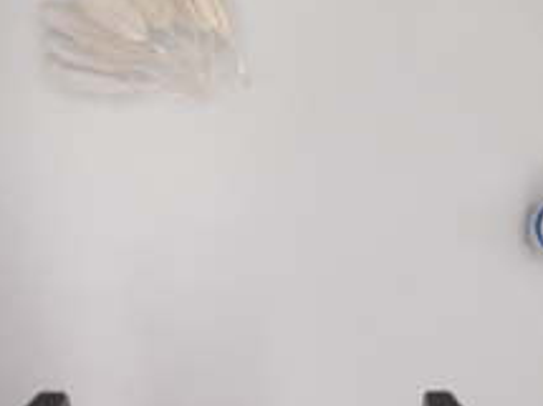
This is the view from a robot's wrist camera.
(1) Work out how far point (238, 41) is from the camera's viewpoint.
A. 41.2 cm
B. 9.5 cm
C. 19.8 cm
Solution: A. 41.2 cm
(2) Range to point (274, 170)?
A. 41.4 cm
B. 24.3 cm
Solution: A. 41.4 cm
(3) how about point (59, 349), is it farther than 20 cm from the camera
A. No
B. Yes
Solution: B. Yes
(4) What is the distance between the camera and point (6, 205)?
A. 181.6 cm
B. 83.8 cm
C. 38.6 cm
D. 393.7 cm
Solution: C. 38.6 cm
